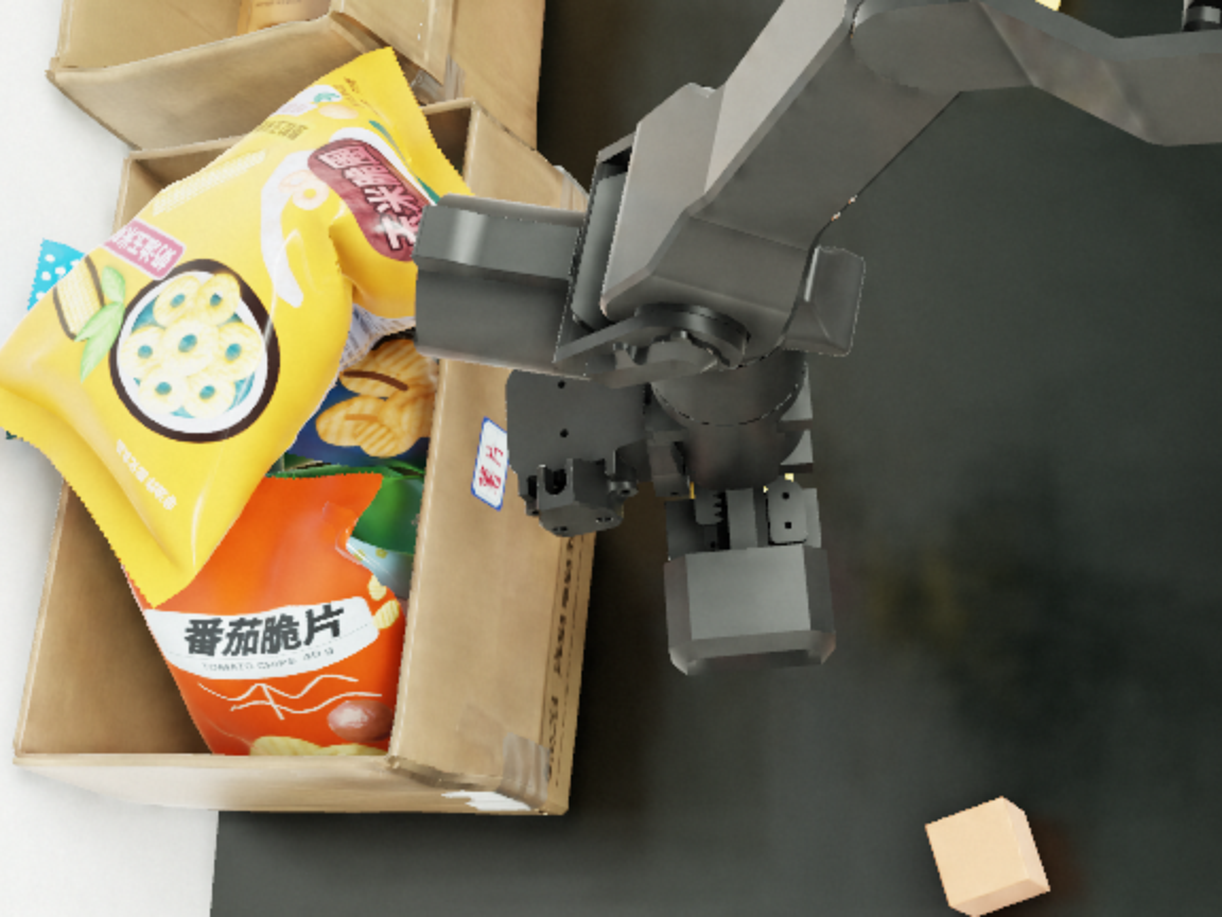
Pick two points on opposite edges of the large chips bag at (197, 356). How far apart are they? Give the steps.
Actual size ≈ 21.8 cm
Edge pixels: (70, 484), (428, 126)
Size in the image = √((428 − 70)² + (484 − 126)²) = 506 px
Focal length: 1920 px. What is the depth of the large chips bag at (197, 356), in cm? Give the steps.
Distance from the camera = focal length × actual size ÷ size in the image = 1920 × 21.8 ÷ 506 = 82.7 cm
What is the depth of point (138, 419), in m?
0.77
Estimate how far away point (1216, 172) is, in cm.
87.9
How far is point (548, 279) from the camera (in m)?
0.62
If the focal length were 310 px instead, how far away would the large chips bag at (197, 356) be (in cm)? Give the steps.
Distance from the camera = focal length × actual size ÷ size in the image = 310 × 21.8 ÷ 506 = 13.4 cm
